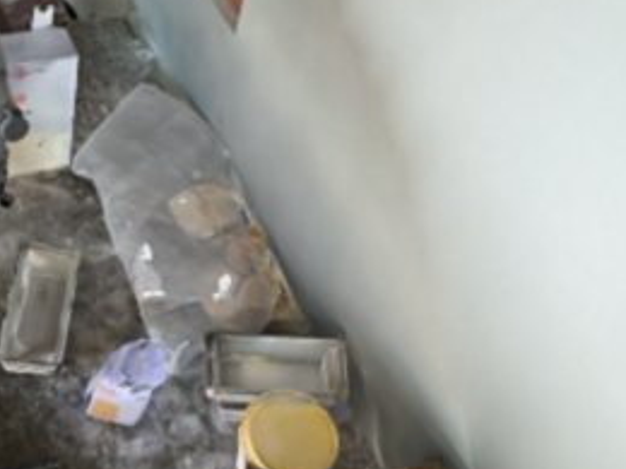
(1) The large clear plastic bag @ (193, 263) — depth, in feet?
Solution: 6.9
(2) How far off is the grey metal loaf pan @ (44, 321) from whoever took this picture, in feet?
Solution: 6.7
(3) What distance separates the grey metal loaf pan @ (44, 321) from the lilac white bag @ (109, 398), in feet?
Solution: 0.9
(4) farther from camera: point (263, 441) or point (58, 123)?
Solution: point (58, 123)
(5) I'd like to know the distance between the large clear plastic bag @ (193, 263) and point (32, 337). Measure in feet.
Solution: 1.2
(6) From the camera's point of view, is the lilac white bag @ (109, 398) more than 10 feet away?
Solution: no
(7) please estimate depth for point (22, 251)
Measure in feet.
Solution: 6.8
